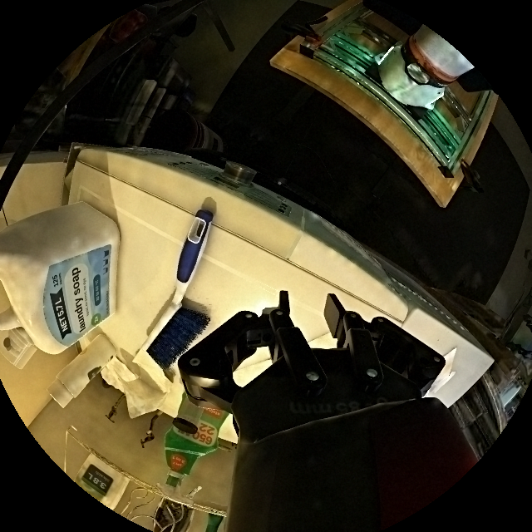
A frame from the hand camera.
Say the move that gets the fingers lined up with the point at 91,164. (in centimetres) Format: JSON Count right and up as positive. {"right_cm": -36.1, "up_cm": 19.0}
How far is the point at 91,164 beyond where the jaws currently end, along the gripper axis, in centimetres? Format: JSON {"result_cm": 10.6}
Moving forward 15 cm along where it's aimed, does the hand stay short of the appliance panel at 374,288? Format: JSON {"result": false}
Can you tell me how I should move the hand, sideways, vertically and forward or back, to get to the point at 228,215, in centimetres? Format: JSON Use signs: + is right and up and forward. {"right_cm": -8.4, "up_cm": 6.8, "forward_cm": 8.9}
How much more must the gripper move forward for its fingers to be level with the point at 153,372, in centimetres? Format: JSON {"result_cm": 12.6}
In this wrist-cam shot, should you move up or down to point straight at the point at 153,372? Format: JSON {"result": "down"}
